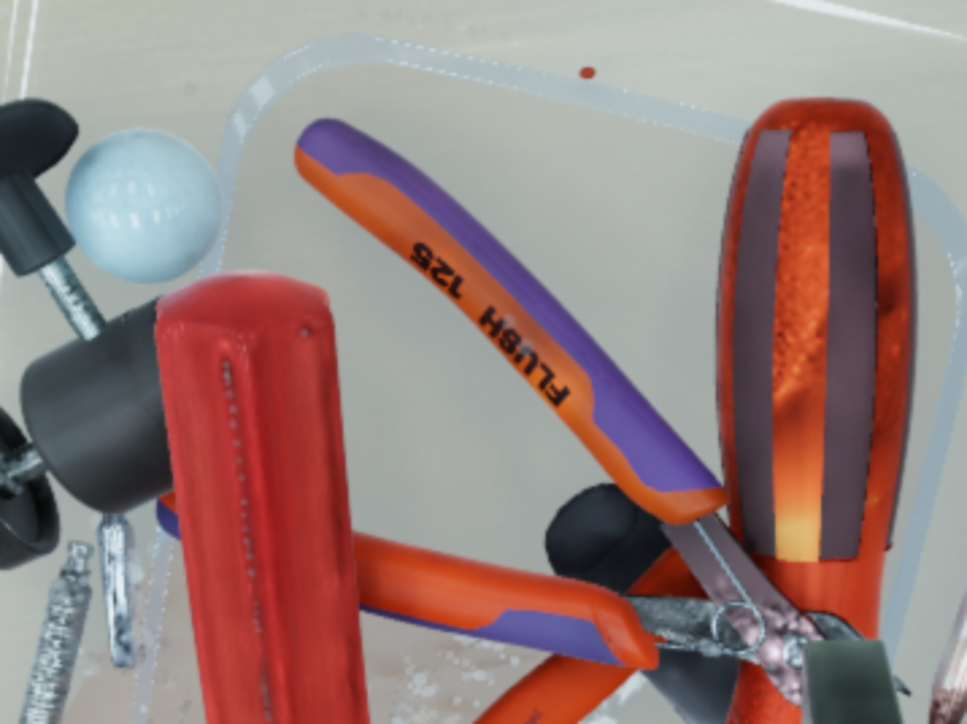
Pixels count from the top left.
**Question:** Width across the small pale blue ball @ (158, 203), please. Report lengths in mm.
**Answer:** Roughly 24 millimeters.

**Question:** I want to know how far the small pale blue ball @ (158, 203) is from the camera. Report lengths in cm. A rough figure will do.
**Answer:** Roughly 29 centimeters.

